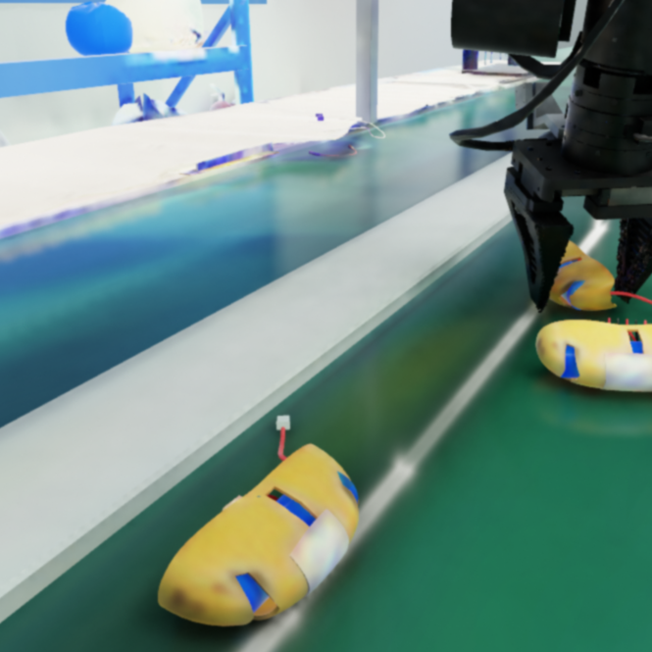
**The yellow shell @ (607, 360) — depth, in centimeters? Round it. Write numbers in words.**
Thirty-eight centimetres

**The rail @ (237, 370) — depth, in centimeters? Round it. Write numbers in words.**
Forty centimetres

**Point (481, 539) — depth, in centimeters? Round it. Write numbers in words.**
Twenty-nine centimetres

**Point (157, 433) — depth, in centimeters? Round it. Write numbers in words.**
Thirty-five centimetres

